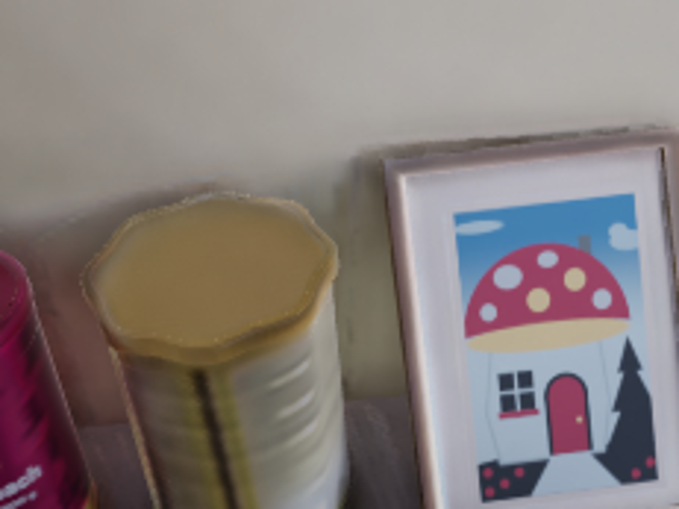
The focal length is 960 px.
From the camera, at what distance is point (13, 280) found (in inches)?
17.44

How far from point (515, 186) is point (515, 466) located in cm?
14.0

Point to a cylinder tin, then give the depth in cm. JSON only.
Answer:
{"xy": [239, 478], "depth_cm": 44.3}

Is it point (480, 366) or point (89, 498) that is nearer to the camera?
point (480, 366)

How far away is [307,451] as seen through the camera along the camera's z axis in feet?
1.49

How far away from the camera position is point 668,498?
19.20 inches

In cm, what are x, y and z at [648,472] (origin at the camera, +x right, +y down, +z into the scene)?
(15.9, 11.1, 48.6)

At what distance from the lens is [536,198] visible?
1.546ft

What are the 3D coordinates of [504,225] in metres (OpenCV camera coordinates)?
(0.083, -0.015, 0.471)

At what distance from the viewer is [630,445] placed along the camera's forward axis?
48.4 cm

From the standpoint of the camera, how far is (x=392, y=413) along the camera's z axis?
1.864 feet

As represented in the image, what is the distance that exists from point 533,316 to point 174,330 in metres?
0.18

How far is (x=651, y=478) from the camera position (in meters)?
0.49

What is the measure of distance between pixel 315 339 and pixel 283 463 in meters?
0.06

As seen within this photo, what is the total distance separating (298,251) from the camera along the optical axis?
17.12 inches

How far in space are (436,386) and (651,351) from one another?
0.11 meters

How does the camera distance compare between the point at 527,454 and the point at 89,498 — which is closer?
the point at 527,454
